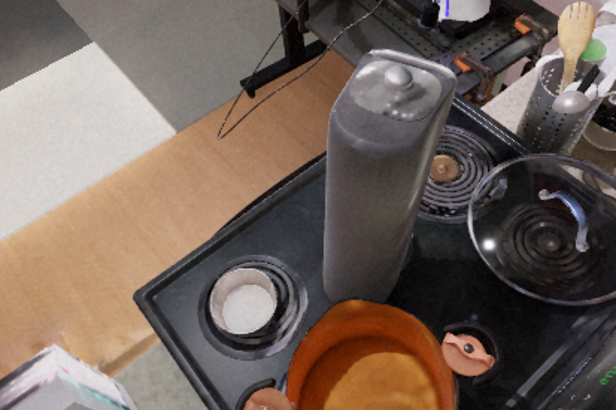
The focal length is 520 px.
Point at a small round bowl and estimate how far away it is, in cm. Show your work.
Location: (236, 304)
Edge pixels: (210, 302), (275, 302)
Size in the image = 275 - 210 = 65 px
Actual size ≈ 10.7 cm
Distance = focal length * actual size / size in the image = 520 * 10.7 / 65 = 85.6 cm
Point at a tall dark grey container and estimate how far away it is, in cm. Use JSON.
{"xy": [372, 136], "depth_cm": 53.4}
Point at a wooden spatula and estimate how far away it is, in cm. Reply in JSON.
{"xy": [570, 46], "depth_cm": 93.9}
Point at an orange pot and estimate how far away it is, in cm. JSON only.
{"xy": [400, 379], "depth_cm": 78.3}
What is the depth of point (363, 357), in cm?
80.5
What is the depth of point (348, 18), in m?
1.425
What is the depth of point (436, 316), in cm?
85.1
